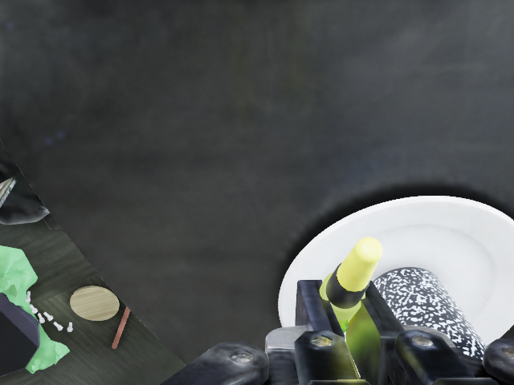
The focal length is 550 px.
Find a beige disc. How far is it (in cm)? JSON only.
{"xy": [95, 309], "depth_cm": 141.1}
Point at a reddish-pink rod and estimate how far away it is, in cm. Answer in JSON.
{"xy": [120, 333], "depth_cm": 146.4}
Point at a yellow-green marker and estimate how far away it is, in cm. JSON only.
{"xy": [356, 280], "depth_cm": 13.2}
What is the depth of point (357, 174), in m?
0.35
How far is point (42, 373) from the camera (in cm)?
157.4
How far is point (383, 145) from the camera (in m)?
0.34
